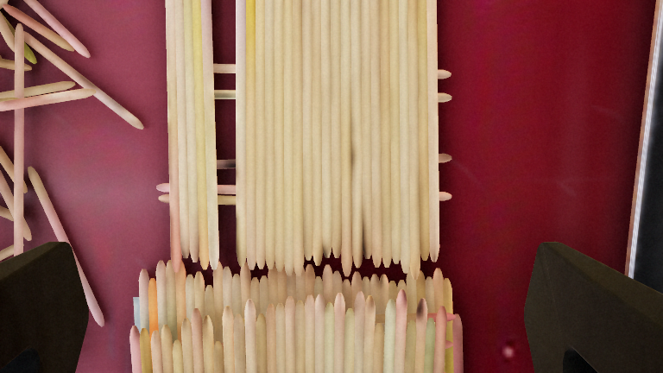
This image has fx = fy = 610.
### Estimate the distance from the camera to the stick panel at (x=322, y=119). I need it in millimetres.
118

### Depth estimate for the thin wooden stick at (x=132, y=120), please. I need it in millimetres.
120

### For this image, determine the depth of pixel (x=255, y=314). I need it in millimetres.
121

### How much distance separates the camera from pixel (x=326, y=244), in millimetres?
119

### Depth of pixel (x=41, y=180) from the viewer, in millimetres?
123

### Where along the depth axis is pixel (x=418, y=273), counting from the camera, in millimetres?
120

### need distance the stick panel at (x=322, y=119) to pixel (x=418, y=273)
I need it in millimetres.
36

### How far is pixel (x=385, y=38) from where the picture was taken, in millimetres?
117

